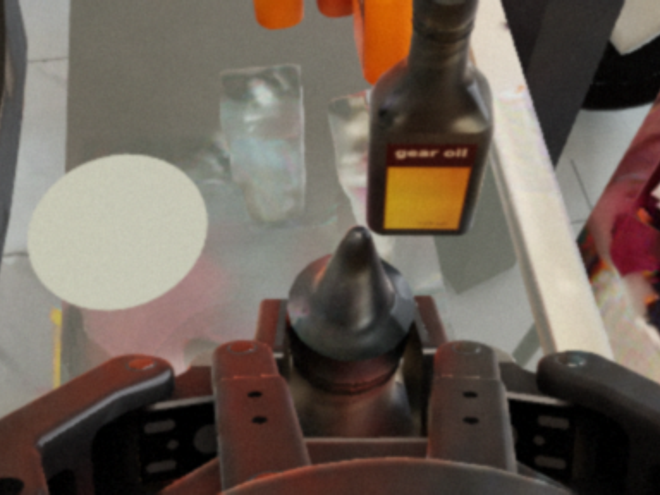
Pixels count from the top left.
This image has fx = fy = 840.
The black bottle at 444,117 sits 14 inches from the camera.
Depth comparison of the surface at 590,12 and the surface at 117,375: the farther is the surface at 590,12.
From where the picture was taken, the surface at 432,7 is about 12 inches away.
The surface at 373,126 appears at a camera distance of 15 inches.
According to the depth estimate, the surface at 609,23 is 41 inches from the camera.
